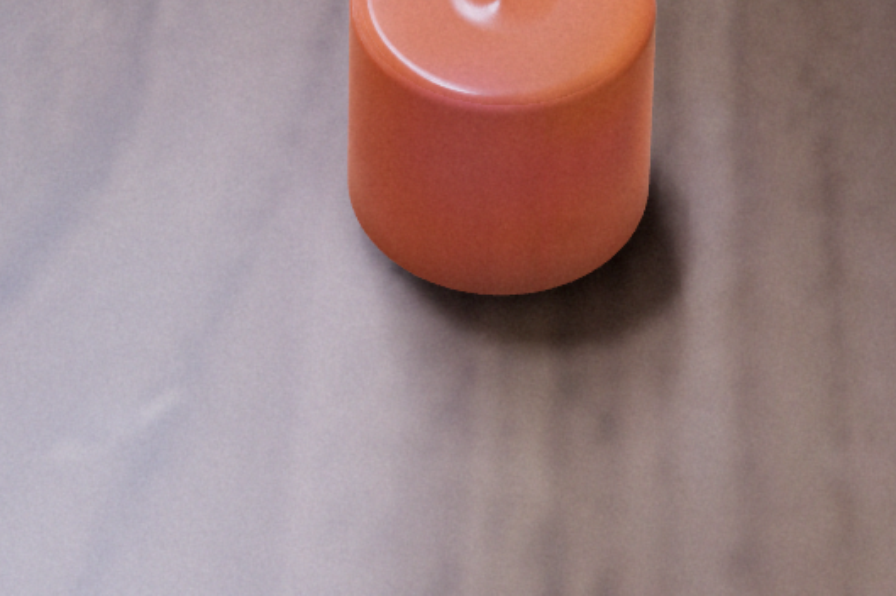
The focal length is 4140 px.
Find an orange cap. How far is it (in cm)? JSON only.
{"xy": [502, 109], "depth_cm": 34.8}
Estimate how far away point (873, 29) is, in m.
0.39
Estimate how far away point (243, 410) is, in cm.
35.7
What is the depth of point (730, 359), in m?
0.36
